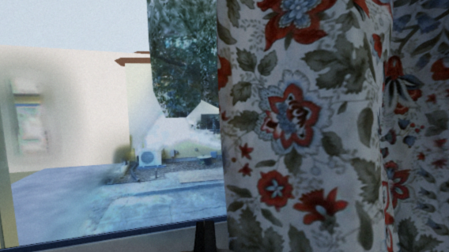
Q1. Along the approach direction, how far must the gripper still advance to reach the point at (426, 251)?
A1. Around 0.014 metres

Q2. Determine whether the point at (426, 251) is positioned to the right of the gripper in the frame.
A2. Yep

